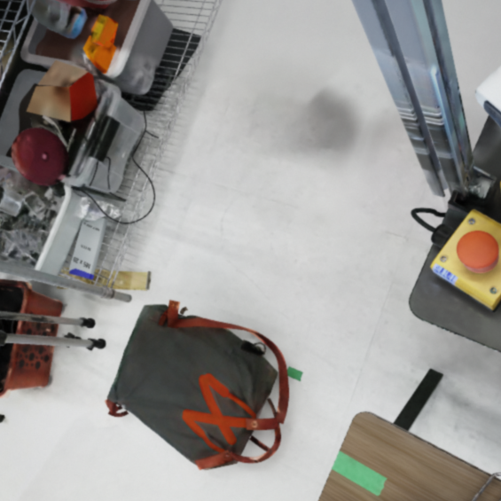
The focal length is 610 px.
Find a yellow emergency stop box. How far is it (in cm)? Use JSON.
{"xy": [497, 258], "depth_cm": 58.0}
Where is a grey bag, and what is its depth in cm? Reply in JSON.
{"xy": [165, 383], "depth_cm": 148.0}
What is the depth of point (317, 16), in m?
1.716
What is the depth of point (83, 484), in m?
1.694
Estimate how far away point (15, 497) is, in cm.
179.0
